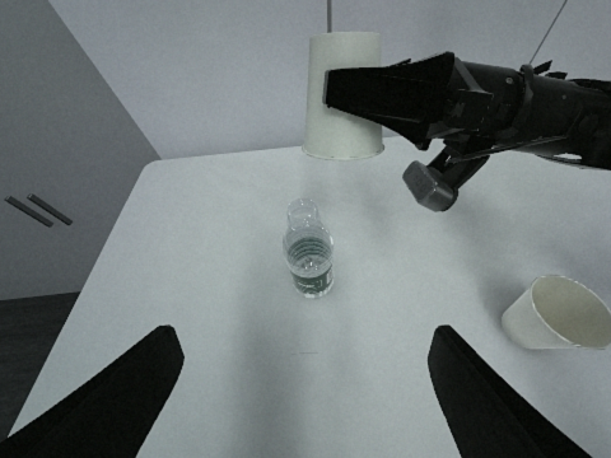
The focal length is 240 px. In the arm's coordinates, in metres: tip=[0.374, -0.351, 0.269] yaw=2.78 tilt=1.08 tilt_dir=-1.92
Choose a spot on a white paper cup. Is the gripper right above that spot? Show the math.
White paper cup: at (587, 326)
Where the gripper would land: (325, 381)
Offset right in the picture ≈ 0.290 m
Offset up in the picture ≈ 0.045 m
Picture right, in the arm's axes = (cos(yaw), sin(yaw)) = (cos(2.78), sin(2.78)) = (-0.935, 0.354)
Picture up, in the arm's axes = (-sin(yaw), cos(yaw)) = (-0.354, -0.935)
Move = offset right × picture right + offset up × picture up = 0.290 × (-0.935, 0.354) + 0.045 × (-0.354, -0.935) = (-0.287, 0.061) m
New position = tip + move = (0.374, -0.351) + (-0.287, 0.061) = (0.087, -0.290) m
Length of the move = √((-0.287)² + 0.061²) = 0.293 m
Lined up (within 0.02 m)? 0.293 ≥ 0.02, so no
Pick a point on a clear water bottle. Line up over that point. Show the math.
Clear water bottle: at (306, 224)
Where the gripper would land: (325, 381)
Offset right in the picture ≈ -0.012 m
Offset up in the picture ≈ 0.114 m
Picture right, in the arm's axes = (cos(yaw), sin(yaw)) = (cos(2.78), sin(2.78)) = (-0.935, 0.354)
Picture up, in the arm's axes = (-sin(yaw), cos(yaw)) = (-0.354, -0.935)
Move = offset right × picture right + offset up × picture up = -0.012 × (-0.935, 0.354) + 0.114 × (-0.354, -0.935) = (-0.029, -0.111) m
New position = tip + move = (0.374, -0.351) + (-0.029, -0.111) = (0.345, -0.462) m
Length of the move = √((-0.029)² + (-0.111)²) = 0.115 m
Already lined up (within 0.02 m)? 0.115 ≥ 0.02, so no
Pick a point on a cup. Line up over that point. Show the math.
Cup: at (349, 135)
Where the gripper would land: (325, 381)
Offset right in the picture ≈ 0.027 m
Offset up in the picture ≈ 0.146 m
Picture right, in the arm's axes = (cos(yaw), sin(yaw)) = (cos(2.78), sin(2.78)) = (-0.935, 0.354)
Picture up, in the arm's axes = (-sin(yaw), cos(yaw)) = (-0.354, -0.935)
Move = offset right × picture right + offset up × picture up = 0.027 × (-0.935, 0.354) + 0.146 × (-0.354, -0.935) = (-0.077, -0.127) m
New position = tip + move = (0.374, -0.351) + (-0.077, -0.127) = (0.297, -0.478) m
Length of the move = √((-0.077)² + (-0.127)²) = 0.149 m
Already lined up (within 0.02 m)? 0.149 ≥ 0.02, so no
